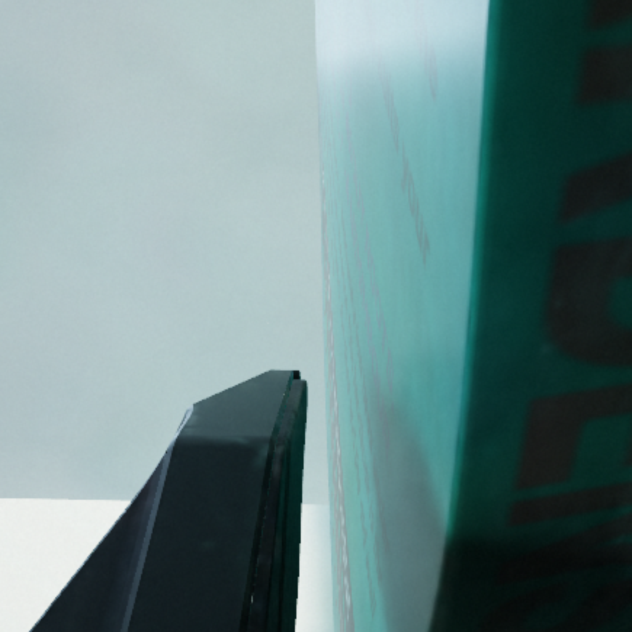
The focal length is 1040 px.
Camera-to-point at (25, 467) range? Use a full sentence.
In this image, the depth of the point at (25, 467) is roughly 180 centimeters.

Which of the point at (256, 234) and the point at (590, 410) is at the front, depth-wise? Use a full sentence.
When the point at (256, 234) and the point at (590, 410) are compared by distance to the camera, the closer is the point at (590, 410).

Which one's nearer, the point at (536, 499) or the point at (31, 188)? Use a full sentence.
Looking at the point at (536, 499) and the point at (31, 188), what sits nearer the lens is the point at (536, 499).

